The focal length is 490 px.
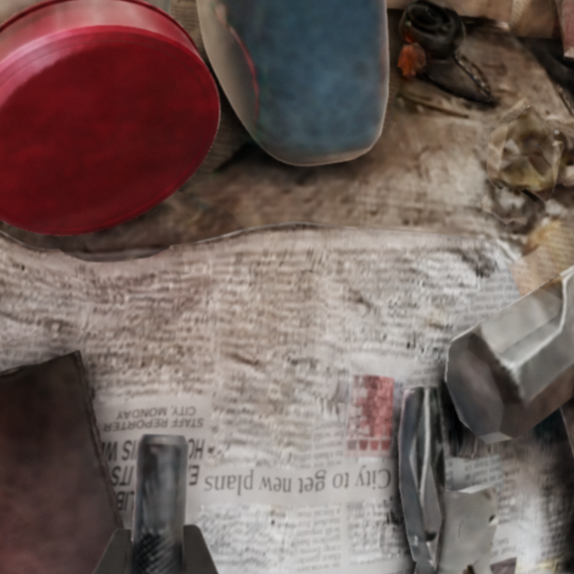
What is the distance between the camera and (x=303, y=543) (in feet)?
0.47

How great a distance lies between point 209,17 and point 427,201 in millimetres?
111

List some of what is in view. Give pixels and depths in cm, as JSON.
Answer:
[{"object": "red jar lid", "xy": [61, 125], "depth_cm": 10.7}]

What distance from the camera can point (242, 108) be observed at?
0.555ft

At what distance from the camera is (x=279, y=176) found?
0.604 feet

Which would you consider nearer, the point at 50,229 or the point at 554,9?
the point at 50,229

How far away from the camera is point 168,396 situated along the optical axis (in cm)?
15.0

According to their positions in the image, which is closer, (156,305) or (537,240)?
(156,305)

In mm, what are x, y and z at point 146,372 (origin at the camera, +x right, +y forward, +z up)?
(-44, 151, -28)

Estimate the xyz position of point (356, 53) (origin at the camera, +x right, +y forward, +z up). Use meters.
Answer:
(0.024, 0.141, 0.071)

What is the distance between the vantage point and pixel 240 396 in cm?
15.5

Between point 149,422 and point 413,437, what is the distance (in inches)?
3.22

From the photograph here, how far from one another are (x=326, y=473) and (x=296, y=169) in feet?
0.37

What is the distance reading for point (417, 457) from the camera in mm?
144

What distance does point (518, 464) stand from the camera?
0.549 feet

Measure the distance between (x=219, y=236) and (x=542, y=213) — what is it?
0.15 metres

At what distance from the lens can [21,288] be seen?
149mm

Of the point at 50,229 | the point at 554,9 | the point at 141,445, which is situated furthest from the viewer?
the point at 554,9
